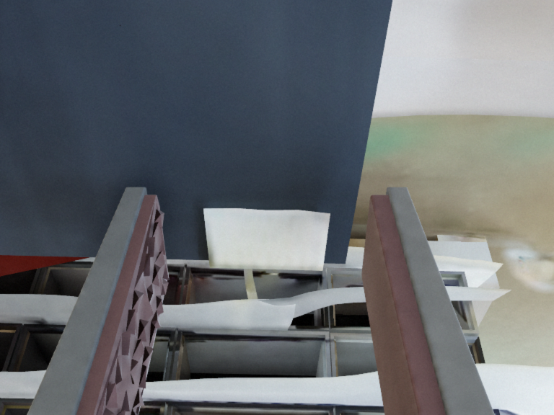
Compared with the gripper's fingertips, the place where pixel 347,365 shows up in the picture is lower.
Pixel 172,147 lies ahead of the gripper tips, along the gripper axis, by 7 millimetres.
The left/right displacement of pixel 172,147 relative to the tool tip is 17 millimetres to the left.
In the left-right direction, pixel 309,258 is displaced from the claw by 9 millimetres to the right.
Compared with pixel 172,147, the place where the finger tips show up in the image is lower.
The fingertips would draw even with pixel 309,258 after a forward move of 11 millimetres.
